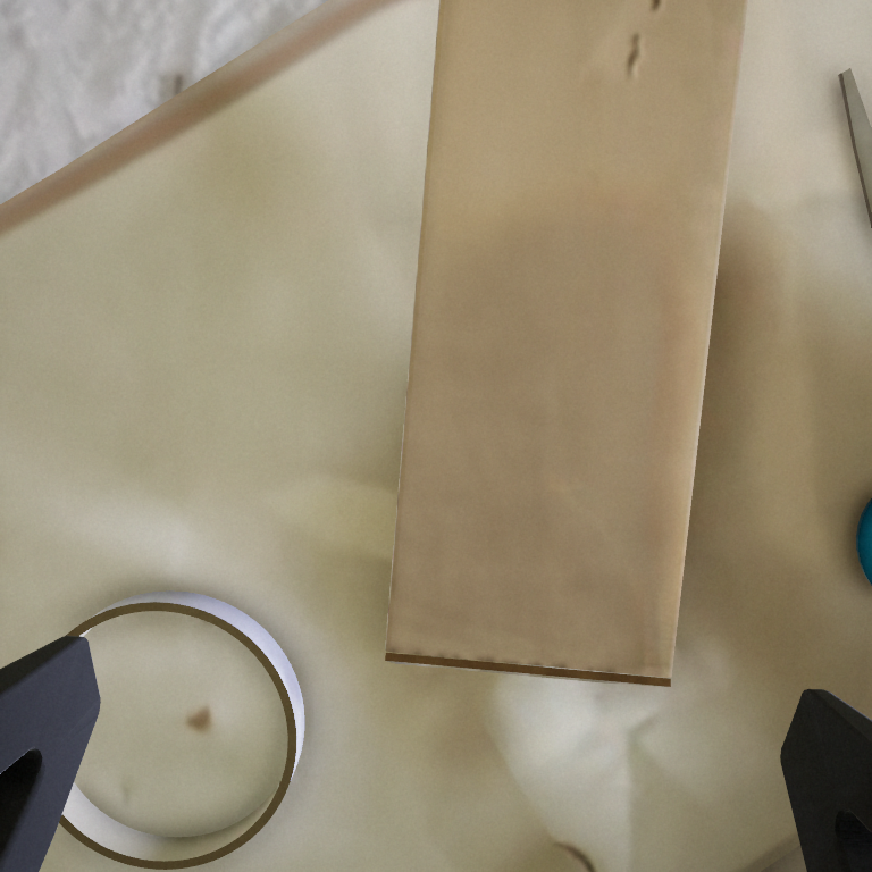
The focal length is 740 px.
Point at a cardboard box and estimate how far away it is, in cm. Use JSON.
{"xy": [531, 386], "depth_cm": 15.6}
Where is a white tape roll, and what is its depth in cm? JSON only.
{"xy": [123, 844], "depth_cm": 22.1}
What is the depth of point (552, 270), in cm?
15.4
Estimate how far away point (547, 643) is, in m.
0.160
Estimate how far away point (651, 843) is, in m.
0.227
